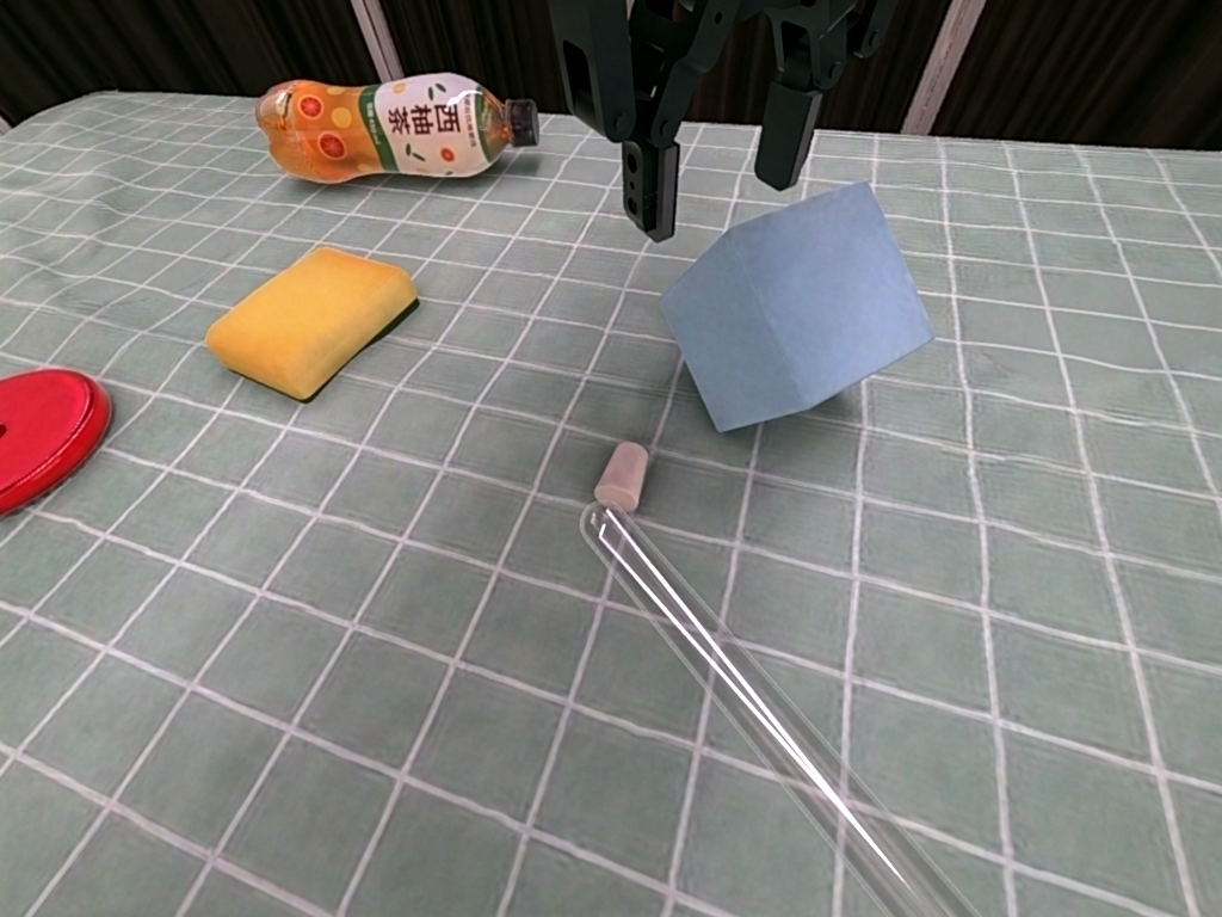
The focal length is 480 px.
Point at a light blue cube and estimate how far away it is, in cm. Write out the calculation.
Pixel: (750, 311)
Edge pixels: (753, 218), (833, 395)
Span in pixels = sqrt((833 - 753)^2 + (395 - 218)^2) = 194 px
Actual span ≈ 6.9 cm
Distance from the camera = focal length * actual span / span in pixels = 480 * 6.9 / 194 = 17.1 cm
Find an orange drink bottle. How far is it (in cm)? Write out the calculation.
Pixel: (316, 136)
Edge pixels: (263, 133), (509, 122)
Span in pixels = sqrt((509 - 263)^2 + (133 - 122)^2) = 246 px
Actual span ≈ 18.2 cm
Distance from the camera = focal length * actual span / span in pixels = 480 * 18.2 / 246 = 35.5 cm
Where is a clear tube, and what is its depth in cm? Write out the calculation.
Pixel: (777, 726)
Edge pixels: (748, 743), (793, 703)
Span in pixels = sqrt((793 - 748)^2 + (743 - 703)^2) = 60 px
Actual span ≈ 1.9 cm
Distance from the camera = focal length * actual span / span in pixels = 480 * 1.9 / 60 = 15.2 cm
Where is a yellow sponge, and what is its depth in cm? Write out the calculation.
Pixel: (362, 309)
Edge pixels: (244, 378), (378, 262)
Span in pixels = sqrt((378 - 244)^2 + (378 - 262)^2) = 177 px
Actual span ≈ 9.8 cm
Distance from the camera = focal length * actual span / span in pixels = 480 * 9.8 / 177 = 26.6 cm
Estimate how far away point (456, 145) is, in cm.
35.2
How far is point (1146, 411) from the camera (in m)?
0.23
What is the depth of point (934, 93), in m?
0.73
